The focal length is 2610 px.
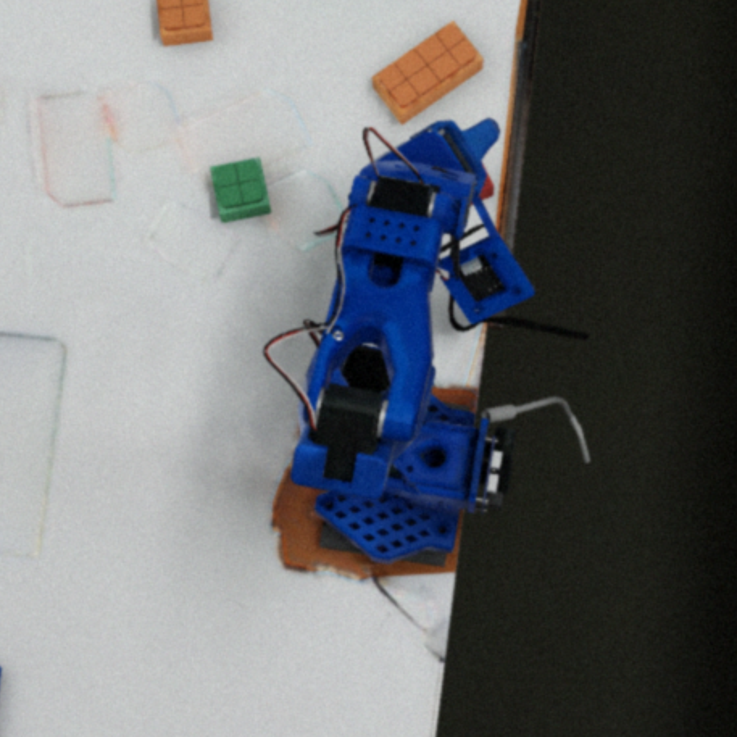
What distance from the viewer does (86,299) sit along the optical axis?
1626mm

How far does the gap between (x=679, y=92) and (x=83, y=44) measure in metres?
0.885

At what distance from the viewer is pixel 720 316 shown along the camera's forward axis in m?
2.362

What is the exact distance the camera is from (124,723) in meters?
1.563

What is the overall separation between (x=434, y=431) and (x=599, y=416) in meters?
0.845

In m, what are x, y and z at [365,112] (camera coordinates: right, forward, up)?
(-0.002, 1.649, 0.162)

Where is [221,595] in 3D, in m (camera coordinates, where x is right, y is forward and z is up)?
(-0.089, 1.579, -0.138)

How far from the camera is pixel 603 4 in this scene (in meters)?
2.437

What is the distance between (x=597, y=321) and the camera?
2365mm

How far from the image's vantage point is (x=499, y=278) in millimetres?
1531

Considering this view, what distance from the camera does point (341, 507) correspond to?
5.124 feet

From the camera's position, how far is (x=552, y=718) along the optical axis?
2281 millimetres

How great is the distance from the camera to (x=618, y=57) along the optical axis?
2.424 m

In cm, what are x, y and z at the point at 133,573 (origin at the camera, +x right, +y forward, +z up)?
(-14.3, 158.4, -12.4)
